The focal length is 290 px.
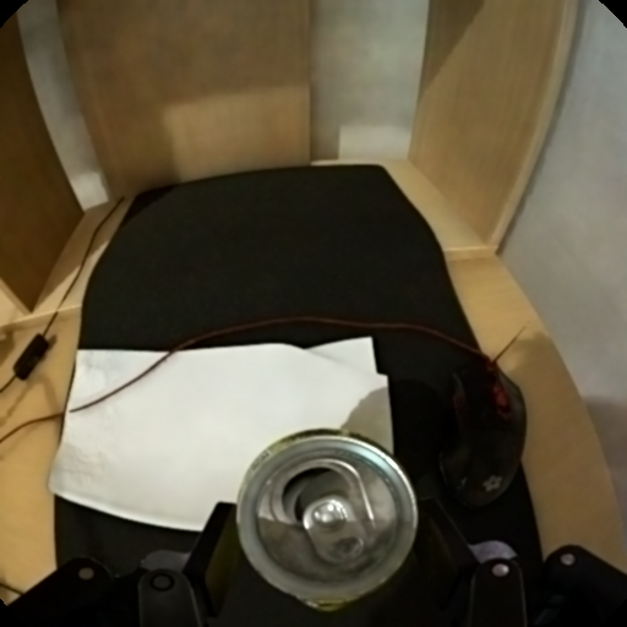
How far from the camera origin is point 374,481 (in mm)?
79

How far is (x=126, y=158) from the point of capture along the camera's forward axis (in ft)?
1.10

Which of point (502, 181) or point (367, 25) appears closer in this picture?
point (502, 181)

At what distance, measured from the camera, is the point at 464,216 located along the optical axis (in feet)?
1.11

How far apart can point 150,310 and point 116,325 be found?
0.04 m

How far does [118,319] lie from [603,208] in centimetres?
78.4

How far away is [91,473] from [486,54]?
0.56 meters

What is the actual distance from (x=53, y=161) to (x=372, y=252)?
0.48 m

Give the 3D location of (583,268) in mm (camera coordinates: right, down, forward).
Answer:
(560, -93, 418)

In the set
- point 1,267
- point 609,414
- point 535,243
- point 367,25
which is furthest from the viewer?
point 535,243

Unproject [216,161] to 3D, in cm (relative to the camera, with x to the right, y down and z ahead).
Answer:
(-14.7, -23.0, 38.3)

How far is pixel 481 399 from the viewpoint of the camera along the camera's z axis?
0.18 meters

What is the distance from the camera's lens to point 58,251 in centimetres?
30.7

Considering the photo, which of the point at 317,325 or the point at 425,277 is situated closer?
the point at 317,325

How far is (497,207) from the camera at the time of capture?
271 millimetres

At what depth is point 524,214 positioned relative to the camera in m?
0.56

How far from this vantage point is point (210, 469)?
0.18 m
